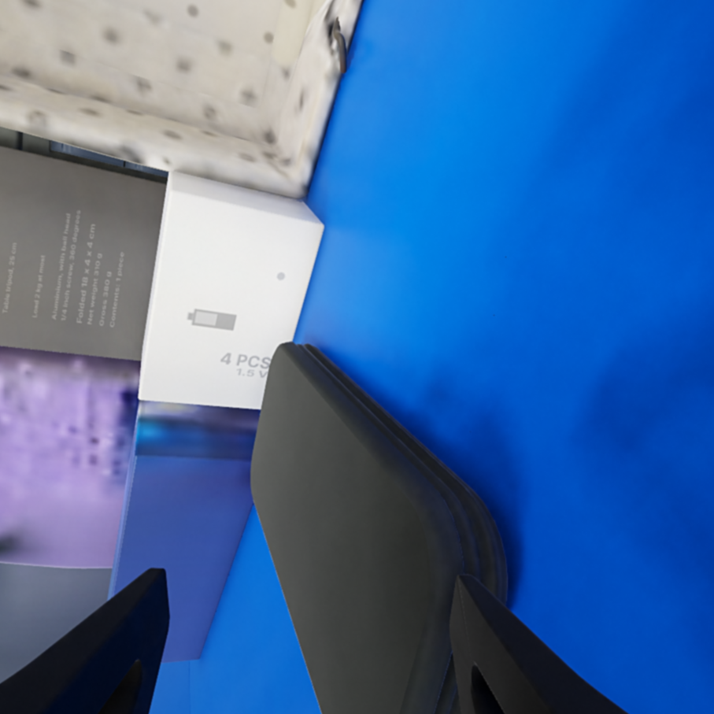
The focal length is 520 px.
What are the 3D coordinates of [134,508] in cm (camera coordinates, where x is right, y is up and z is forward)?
(-15.3, -10.3, 35.3)

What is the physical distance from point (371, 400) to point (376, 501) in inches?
2.37

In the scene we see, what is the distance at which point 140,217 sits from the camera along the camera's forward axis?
0.381 meters

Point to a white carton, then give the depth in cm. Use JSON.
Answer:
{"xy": [208, 267], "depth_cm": 30.1}

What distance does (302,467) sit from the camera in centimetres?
23.0

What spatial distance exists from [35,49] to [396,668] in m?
0.400

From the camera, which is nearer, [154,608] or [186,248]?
[154,608]

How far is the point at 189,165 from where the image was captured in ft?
1.040

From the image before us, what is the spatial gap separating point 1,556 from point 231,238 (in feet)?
1.299

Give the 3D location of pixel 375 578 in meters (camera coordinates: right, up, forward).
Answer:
(0.005, -0.065, 0.156)

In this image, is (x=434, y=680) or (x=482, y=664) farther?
(x=434, y=680)

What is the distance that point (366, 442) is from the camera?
0.174 metres

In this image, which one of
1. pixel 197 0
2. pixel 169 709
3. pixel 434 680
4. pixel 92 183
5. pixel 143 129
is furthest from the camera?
pixel 169 709

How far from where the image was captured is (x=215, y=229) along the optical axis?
29.1 cm

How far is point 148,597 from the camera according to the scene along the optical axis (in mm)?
88

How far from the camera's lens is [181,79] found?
0.356 m

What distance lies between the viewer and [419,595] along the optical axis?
133mm

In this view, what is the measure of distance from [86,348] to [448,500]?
0.323 meters
